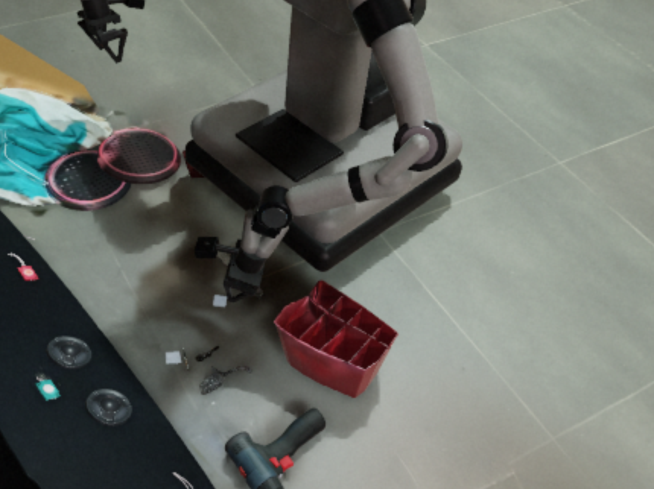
(1) the pink-rimmed grey disc located at x=113, y=157 or the point at x=358, y=9 nearer to camera
Solution: The point at x=358, y=9
(2) What depth would a depth sensor at the camera report for the point at x=82, y=97?
Solution: Approx. 201 cm
(3) In this picture, how far from the camera is the red plastic bin located at x=353, y=350?
Solution: Approx. 147 cm
(4) The point at x=134, y=160 is how far from the camera?
Solution: Approx. 182 cm
(5) Determine whether the point at x=0, y=93 is located at a distance greater than 400 cm from the camera.
Solution: No
(6) is the point at x=102, y=132 nearer to camera compared to the point at x=44, y=265
Solution: No
